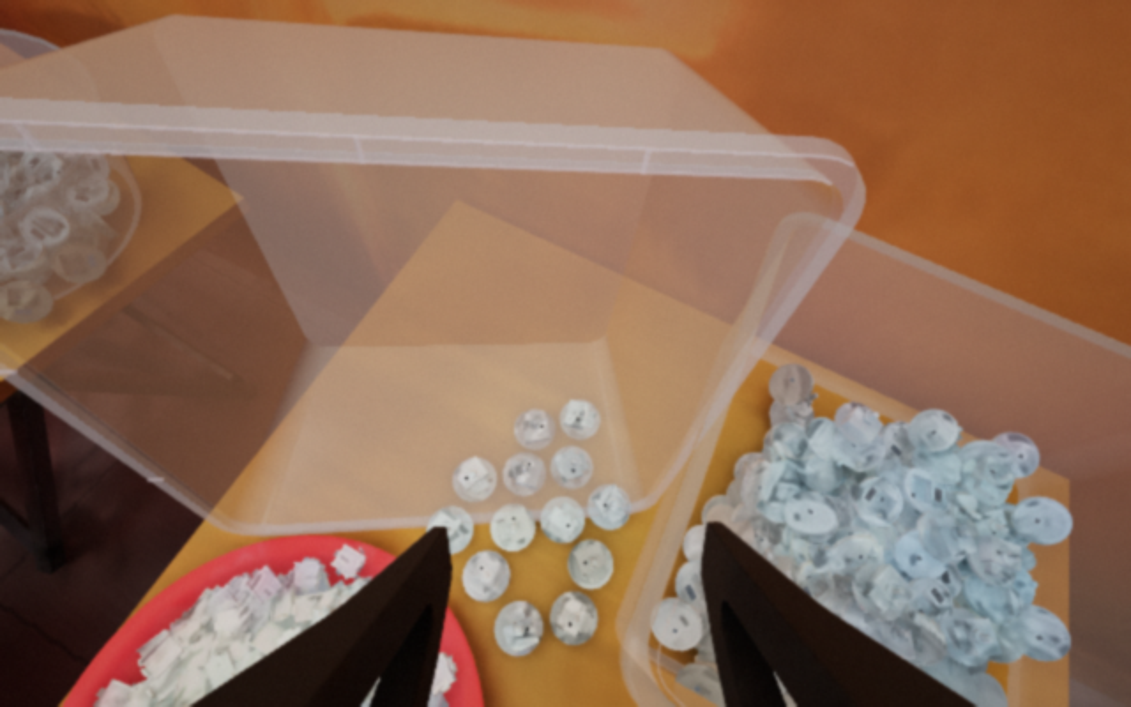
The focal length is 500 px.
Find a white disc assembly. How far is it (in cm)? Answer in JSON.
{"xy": [478, 571], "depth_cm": 33.8}
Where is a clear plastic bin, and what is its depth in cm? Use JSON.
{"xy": [377, 306], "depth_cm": 37.1}
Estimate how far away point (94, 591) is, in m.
0.77
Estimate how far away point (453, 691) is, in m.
0.31
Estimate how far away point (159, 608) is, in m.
0.30
